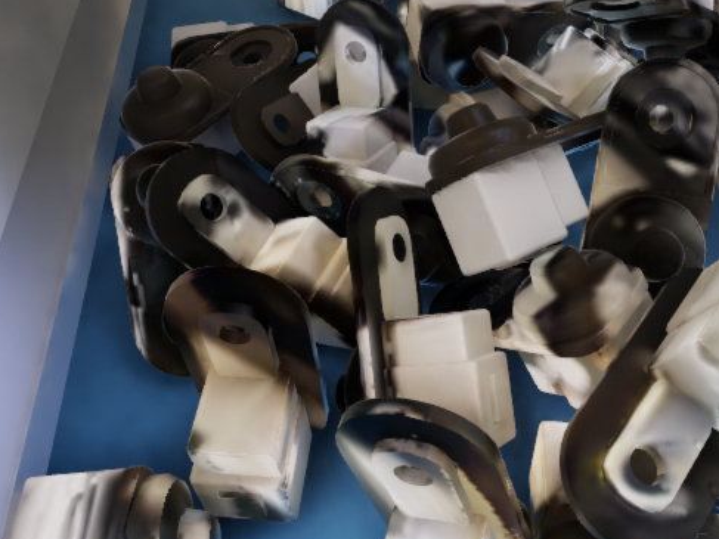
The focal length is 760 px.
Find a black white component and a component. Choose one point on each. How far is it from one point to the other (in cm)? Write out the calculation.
Black white component: at (660, 402), depth ~ 12.4 cm
Component: at (490, 225), depth ~ 14.9 cm
Offset across the image ~ 3.8 cm
Depth offset = 14.9 - 12.4 = 2.5 cm
Distance = sqrt(offset across the image**2 + depth offset**2) = sqrt(3.8**2 + 2.5**2) = 4.5 cm
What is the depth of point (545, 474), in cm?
13.2
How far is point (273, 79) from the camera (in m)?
0.205
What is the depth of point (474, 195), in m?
0.150
